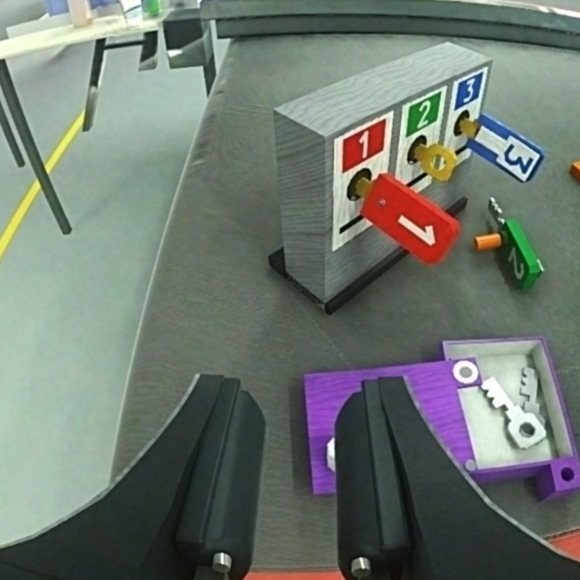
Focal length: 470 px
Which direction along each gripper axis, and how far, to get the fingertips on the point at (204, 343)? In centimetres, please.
left: 9.5 cm, down: 13.8 cm and forward: 24.1 cm
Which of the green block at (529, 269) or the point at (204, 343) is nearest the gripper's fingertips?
the point at (204, 343)
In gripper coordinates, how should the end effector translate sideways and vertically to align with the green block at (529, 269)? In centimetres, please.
right: 19.7 cm and down: 8.5 cm
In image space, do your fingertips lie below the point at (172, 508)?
no
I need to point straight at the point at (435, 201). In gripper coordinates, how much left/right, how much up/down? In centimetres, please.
right: 12.0 cm and down: 4.4 cm
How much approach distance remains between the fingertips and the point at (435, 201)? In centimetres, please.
35.3 cm
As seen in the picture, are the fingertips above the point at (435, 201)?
no
